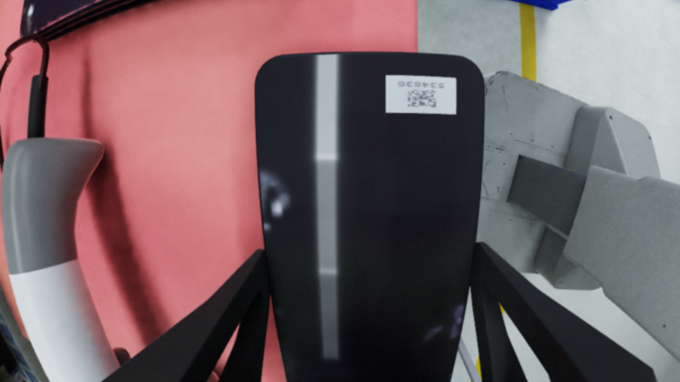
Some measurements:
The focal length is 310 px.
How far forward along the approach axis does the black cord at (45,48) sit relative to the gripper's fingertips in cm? 2.4 cm.
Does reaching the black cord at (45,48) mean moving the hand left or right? Left.
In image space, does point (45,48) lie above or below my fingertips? Above.
